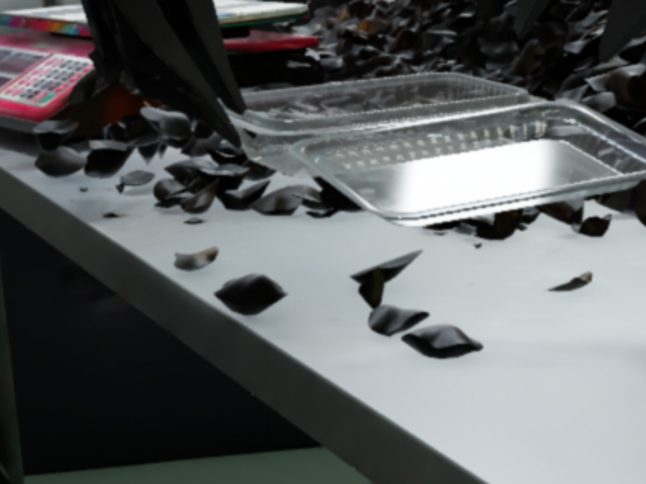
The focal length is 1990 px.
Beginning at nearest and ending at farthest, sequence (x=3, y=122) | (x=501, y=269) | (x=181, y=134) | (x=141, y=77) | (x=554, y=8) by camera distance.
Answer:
1. (x=141, y=77)
2. (x=501, y=269)
3. (x=181, y=134)
4. (x=554, y=8)
5. (x=3, y=122)

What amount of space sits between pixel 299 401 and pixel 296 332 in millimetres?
67

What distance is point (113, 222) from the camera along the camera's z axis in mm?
1531

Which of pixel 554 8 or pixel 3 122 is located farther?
pixel 3 122

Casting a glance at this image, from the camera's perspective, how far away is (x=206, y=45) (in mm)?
1131

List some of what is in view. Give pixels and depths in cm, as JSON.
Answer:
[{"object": "clear plastic box", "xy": [509, 143], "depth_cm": 111.5}, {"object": "loose mushroom", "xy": [442, 343], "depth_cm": 107.7}, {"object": "weighing scale platform", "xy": [32, 20], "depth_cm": 205.5}]

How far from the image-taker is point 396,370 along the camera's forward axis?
106.7 centimetres

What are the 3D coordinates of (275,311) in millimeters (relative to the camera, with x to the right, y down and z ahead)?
(-29, 42, 1215)

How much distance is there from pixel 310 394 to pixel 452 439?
15.9cm

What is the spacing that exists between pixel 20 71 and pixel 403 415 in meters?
1.11

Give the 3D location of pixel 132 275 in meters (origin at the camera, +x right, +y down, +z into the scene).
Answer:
(-0.136, 0.024, 1.420)

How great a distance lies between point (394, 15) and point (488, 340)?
0.99 meters

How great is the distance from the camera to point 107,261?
1483 mm

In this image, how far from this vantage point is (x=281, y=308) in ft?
4.01

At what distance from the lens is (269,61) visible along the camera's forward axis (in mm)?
2005

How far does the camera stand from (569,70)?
6.077ft

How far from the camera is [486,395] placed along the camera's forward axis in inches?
39.67
